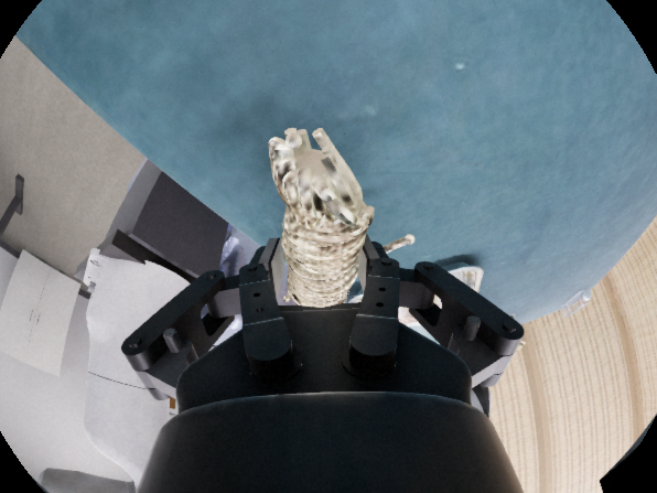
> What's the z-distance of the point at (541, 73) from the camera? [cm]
10 cm
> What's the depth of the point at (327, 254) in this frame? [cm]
12 cm
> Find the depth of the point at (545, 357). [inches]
30 in
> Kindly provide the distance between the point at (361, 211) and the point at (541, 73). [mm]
154 mm
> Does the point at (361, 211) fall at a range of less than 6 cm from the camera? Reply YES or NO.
NO
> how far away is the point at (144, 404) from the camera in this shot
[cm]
18 cm
